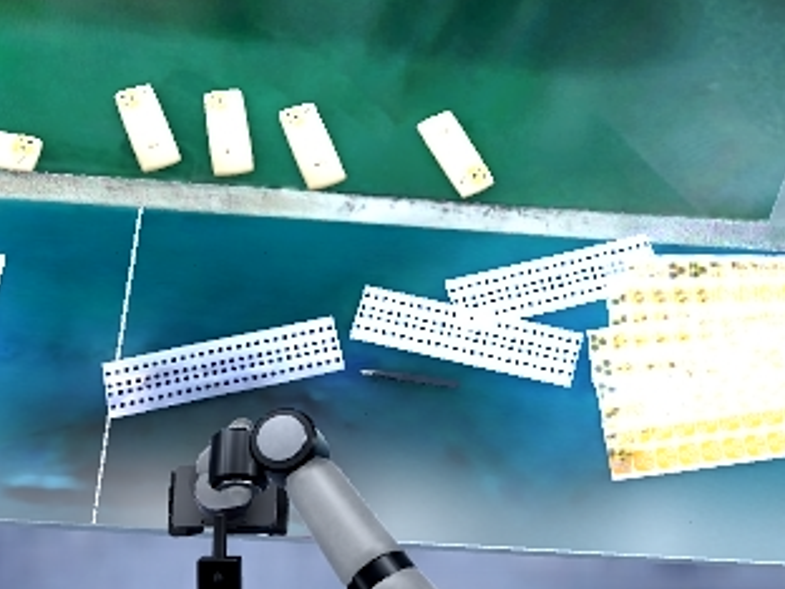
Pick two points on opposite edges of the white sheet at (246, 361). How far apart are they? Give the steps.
Physical size ~ 29.9 cm
Opposite edges: (105, 391), (337, 342)
Size in the image = sqrt((337 - 105)**2 + (391 - 342)**2) = 237 px
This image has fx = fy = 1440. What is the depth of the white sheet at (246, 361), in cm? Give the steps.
Distance = focal length * physical size / size in the image = 1440 * 29.9 / 237 = 181.7 cm
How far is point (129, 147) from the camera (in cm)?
198.9
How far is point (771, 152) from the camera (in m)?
2.068
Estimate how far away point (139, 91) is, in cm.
201.3
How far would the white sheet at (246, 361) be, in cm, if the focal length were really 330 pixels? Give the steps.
Distance = focal length * physical size / size in the image = 330 * 29.9 / 237 = 41.6 cm
